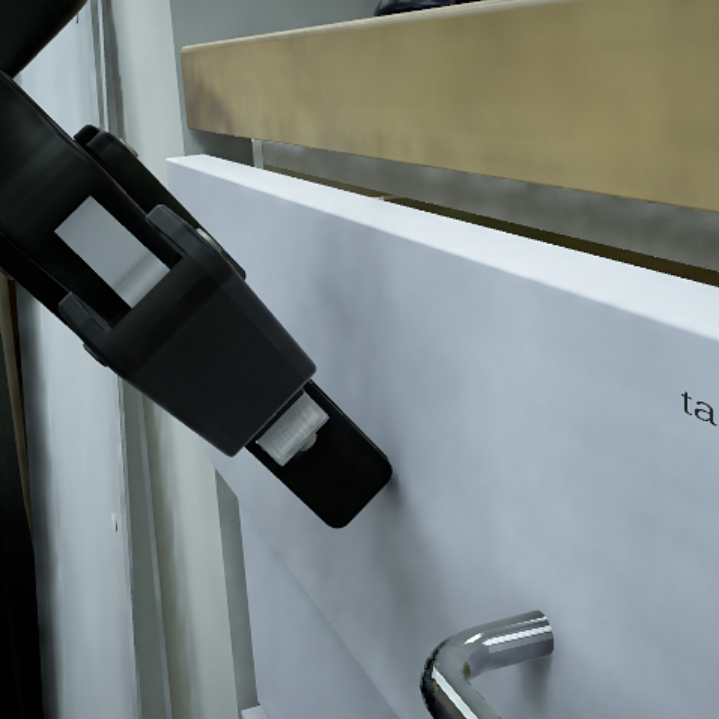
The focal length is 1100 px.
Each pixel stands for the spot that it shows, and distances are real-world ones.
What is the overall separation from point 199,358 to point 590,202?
10.1cm

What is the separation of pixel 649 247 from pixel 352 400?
0.319 feet

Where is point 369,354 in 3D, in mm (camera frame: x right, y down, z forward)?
(2, -1, 275)

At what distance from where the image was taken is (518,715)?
0.740 feet

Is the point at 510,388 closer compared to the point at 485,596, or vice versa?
the point at 510,388

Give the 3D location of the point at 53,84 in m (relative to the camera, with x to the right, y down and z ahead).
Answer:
(-0.226, -0.203, 0.810)

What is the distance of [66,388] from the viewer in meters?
0.913

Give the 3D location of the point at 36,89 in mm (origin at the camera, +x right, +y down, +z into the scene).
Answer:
(-265, -222, 902)

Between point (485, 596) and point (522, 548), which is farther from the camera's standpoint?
point (485, 596)

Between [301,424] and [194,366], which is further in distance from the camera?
[301,424]

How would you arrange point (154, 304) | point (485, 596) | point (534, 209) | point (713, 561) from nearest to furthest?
point (713, 561)
point (154, 304)
point (485, 596)
point (534, 209)

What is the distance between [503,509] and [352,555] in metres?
0.109

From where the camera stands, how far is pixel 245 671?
0.591 meters

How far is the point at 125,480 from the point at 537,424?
0.556 metres

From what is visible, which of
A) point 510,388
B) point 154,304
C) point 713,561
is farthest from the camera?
point 510,388

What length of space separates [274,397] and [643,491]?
0.084m

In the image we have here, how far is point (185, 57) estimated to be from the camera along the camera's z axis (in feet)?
1.624

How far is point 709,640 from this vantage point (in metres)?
0.158

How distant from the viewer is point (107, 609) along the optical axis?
81.2 centimetres

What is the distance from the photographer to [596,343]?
6.82 inches

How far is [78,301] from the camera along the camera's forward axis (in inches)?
7.46

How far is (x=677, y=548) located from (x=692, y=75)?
0.073 metres

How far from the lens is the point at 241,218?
1.235 ft
